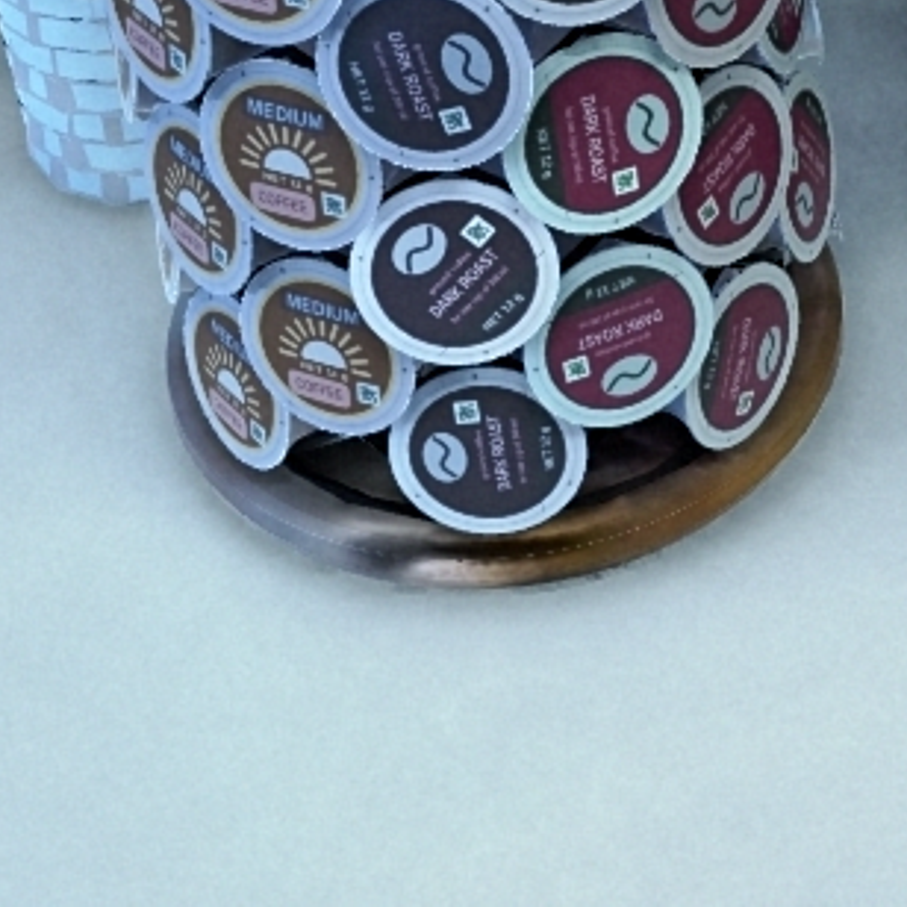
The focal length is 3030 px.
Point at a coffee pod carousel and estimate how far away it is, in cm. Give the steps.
Location: (449, 142)
Edges: (115, 55), (815, 1)
Size in pixels = √((815 - 115)² + (55 - 1)²) = 702 px
Physical size ≈ 17.8 cm
Distance = focal length × physical size / size in pixels = 3030 × 17.8 / 702 = 76.8 cm
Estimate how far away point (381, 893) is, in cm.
73.8
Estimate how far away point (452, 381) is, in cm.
76.8
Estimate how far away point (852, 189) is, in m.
0.921
